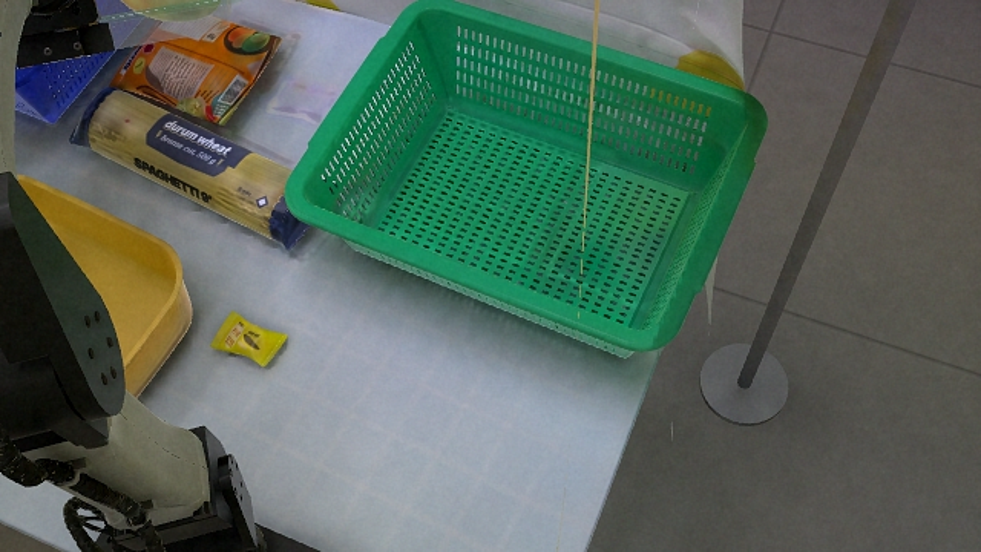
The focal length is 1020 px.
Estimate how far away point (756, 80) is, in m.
1.961
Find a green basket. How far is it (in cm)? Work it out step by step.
Location: (662, 290)
Endpoints: (344, 88), (723, 240)
Size in the image = sqrt((723 - 344)^2 + (240 - 88)^2) = 408 px
Actual size: about 35.2 cm
Distance from the camera = focal length * actual size / size in the image = 1020 * 35.2 / 408 = 88.0 cm
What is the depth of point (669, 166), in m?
0.950
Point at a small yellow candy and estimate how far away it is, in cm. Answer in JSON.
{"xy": [242, 335], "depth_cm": 88.4}
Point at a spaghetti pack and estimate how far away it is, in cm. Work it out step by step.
Location: (140, 126)
Endpoints: (183, 196), (214, 133)
Size in the image = sqrt((214 - 183)^2 + (196 - 133)^2) = 70 px
Actual size: about 6.6 cm
Distance from the camera = focal length * actual size / size in the image = 1020 * 6.6 / 70 = 96.2 cm
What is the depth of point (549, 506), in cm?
81.2
